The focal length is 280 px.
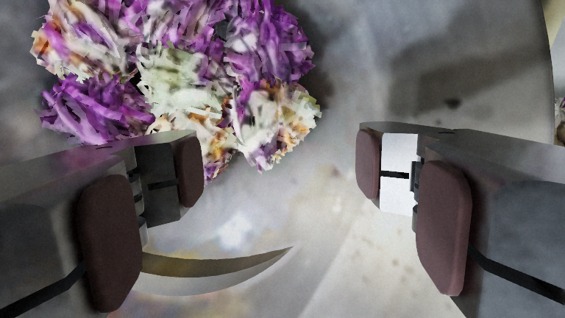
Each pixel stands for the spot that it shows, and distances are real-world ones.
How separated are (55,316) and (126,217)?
0.082 feet

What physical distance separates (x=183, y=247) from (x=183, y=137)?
164mm

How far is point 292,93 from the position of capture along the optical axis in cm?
20.5

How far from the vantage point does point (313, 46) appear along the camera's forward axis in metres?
0.230

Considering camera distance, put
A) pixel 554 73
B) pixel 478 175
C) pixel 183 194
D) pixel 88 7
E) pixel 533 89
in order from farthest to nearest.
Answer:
pixel 554 73, pixel 88 7, pixel 533 89, pixel 183 194, pixel 478 175

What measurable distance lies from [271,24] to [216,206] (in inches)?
6.39

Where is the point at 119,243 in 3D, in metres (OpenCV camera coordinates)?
(-0.039, 0.020, 0.067)

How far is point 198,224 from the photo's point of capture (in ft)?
0.846

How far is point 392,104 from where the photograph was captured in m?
0.209

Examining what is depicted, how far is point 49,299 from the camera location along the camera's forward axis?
50 mm

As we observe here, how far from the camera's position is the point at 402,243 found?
0.203 meters

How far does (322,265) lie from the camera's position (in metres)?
0.231

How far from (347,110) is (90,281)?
20.7 centimetres

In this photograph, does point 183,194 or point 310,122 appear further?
point 310,122

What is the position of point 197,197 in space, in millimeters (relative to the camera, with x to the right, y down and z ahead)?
(-40, 18, 132)

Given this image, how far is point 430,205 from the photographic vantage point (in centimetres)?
7.0

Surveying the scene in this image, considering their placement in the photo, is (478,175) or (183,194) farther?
(183,194)

